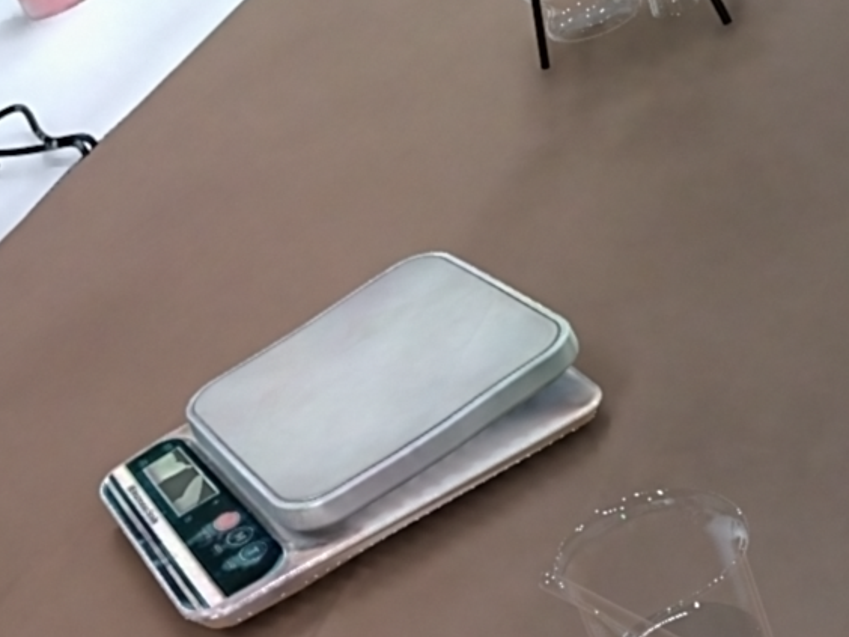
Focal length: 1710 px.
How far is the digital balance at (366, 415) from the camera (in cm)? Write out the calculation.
Actual size ≈ 20.0 cm
Edges: (137, 550), (548, 310)
Size in the image = √((548 − 137)² + (550 − 310)²) = 476 px
Depth = focal length × actual size ÷ size in the image = 1710 × 20.0 ÷ 476 = 71.8 cm
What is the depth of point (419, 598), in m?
0.657
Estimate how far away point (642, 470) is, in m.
0.666
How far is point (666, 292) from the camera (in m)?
0.768
